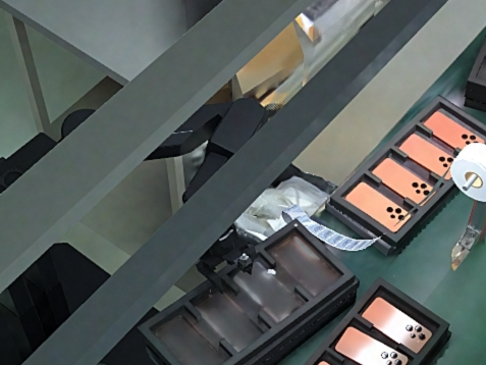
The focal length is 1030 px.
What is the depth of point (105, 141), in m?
1.26
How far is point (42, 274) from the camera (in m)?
2.61
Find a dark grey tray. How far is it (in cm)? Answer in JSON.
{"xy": [195, 348], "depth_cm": 238.0}
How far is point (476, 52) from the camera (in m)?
3.09
